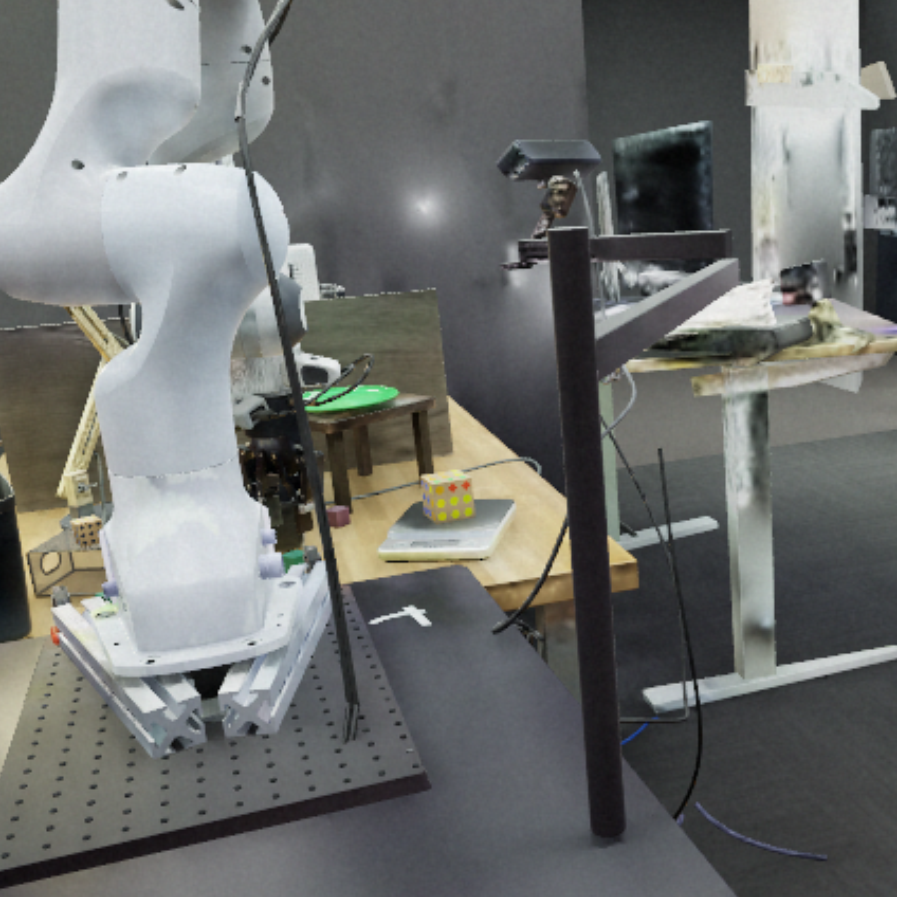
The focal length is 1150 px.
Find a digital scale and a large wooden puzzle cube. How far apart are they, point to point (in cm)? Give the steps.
Digital scale: at (424, 546), depth: about 147.7 cm
Large wooden puzzle cube: at (458, 502), depth: about 154.7 cm
Offset in the image plane: about 6.9 cm
Depth offset = 154.7 - 147.7 = 7.0 cm
Distance = sqrt(offset in the image plane^2 + depth offset^2) = sqrt(6.9^2 + 7.0^2) = 9.8 cm
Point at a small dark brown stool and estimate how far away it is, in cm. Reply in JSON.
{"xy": [415, 407], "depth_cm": 175.6}
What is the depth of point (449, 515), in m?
1.546
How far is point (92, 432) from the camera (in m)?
1.740
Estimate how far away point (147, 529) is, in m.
0.961
